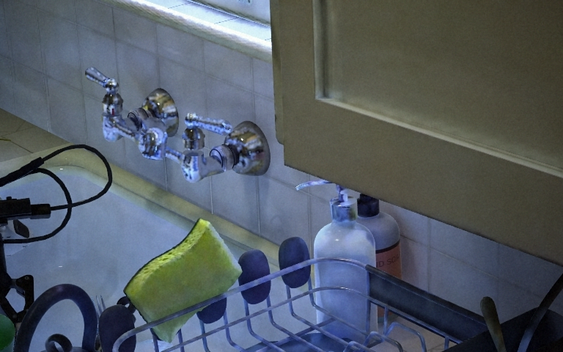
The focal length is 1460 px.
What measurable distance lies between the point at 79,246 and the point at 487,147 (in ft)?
4.195

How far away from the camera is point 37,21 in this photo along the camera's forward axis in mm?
2311

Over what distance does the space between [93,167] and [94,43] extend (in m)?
0.199

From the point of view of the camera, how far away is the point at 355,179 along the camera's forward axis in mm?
1226

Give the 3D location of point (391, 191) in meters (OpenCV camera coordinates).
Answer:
(0.090, 0.013, 1.197)

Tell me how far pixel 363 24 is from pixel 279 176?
732 mm

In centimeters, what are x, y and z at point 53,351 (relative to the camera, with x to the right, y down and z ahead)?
(-27.3, 21.0, 175.0)

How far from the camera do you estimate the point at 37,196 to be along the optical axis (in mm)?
2277

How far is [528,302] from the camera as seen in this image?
1593mm

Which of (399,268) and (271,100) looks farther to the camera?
(271,100)

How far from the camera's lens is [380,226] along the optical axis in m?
1.694

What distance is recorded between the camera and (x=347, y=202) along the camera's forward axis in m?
1.637

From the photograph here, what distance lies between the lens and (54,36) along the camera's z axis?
7.475 feet

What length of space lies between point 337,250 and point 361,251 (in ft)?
0.090

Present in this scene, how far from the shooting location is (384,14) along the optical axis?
116.0 cm

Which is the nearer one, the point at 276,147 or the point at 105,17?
the point at 276,147

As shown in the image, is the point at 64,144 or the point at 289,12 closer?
the point at 289,12
